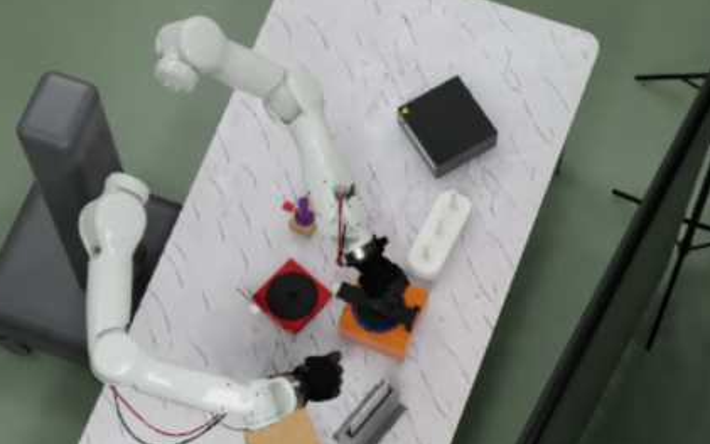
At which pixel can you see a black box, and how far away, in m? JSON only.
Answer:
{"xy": [457, 119], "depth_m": 4.686}

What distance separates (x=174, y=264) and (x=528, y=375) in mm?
1137

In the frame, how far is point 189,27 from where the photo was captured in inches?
166.30

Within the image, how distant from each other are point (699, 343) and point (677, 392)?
0.15 m

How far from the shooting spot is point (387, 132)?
187.51 inches

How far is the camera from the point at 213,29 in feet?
13.97

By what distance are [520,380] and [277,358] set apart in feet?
3.15

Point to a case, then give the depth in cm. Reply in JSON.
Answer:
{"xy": [284, 296], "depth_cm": 459.0}

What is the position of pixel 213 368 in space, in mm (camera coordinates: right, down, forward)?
(-326, 338, 4539)

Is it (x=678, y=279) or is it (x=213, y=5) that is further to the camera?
(x=213, y=5)

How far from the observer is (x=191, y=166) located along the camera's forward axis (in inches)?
217.73

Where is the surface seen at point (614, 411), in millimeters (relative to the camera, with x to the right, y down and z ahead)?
(691, 503, 5231)

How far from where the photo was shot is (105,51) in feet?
18.62

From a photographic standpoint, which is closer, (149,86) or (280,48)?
(280,48)

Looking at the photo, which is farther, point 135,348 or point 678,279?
point 678,279

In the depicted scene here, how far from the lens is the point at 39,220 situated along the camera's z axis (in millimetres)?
5212

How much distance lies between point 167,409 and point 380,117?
883 mm

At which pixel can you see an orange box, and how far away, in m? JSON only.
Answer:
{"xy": [353, 296], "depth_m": 4.496}

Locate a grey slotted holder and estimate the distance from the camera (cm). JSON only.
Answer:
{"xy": [373, 433], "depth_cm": 445.0}

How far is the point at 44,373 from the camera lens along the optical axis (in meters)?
5.30

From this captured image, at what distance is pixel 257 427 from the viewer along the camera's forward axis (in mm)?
4075
